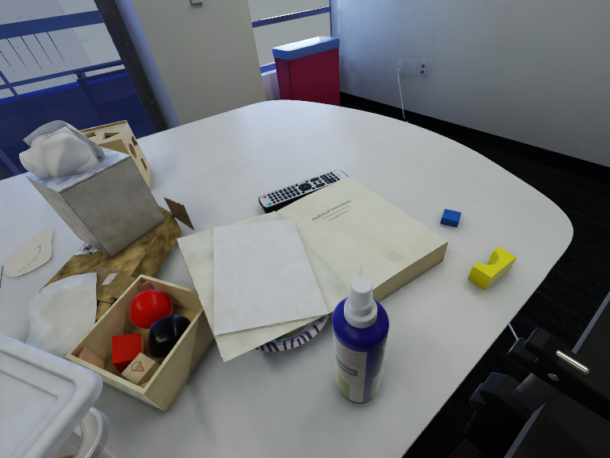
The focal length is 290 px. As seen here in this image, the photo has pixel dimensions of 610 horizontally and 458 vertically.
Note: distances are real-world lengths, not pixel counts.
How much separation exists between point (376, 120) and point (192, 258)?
736 millimetres

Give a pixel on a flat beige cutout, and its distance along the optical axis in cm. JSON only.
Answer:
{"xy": [32, 253], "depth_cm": 58.8}

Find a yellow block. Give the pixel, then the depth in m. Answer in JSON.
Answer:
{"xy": [486, 275], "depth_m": 0.401}

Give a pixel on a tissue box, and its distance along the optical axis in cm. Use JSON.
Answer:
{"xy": [114, 190], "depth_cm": 44.6}

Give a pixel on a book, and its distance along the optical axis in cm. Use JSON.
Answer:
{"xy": [380, 238], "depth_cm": 45.5}

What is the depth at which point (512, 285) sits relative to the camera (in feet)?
1.37

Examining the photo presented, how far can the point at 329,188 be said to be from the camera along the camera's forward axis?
1.880 ft

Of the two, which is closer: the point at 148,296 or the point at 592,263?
the point at 148,296

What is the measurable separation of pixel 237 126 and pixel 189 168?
29.0 centimetres

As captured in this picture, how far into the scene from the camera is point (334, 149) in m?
0.79

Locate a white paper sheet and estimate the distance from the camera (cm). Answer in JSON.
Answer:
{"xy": [260, 252], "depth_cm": 44.4}

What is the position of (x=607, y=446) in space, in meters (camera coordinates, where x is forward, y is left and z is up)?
(0.169, -0.178, -0.128)

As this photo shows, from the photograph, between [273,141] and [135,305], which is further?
[273,141]

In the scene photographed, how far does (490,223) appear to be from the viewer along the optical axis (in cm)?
51.9

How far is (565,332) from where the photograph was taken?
110.9 cm

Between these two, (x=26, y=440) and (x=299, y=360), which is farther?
(x=299, y=360)

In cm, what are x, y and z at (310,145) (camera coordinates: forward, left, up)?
(83.2, -1.7, 24.3)

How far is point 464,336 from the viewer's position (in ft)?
1.22

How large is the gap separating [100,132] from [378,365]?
0.79 meters

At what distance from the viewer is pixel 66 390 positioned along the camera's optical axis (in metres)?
0.25

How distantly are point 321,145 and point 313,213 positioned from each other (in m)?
0.37

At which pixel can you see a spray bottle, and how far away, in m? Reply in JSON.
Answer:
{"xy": [351, 373], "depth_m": 0.272}

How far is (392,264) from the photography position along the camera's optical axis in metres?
0.41
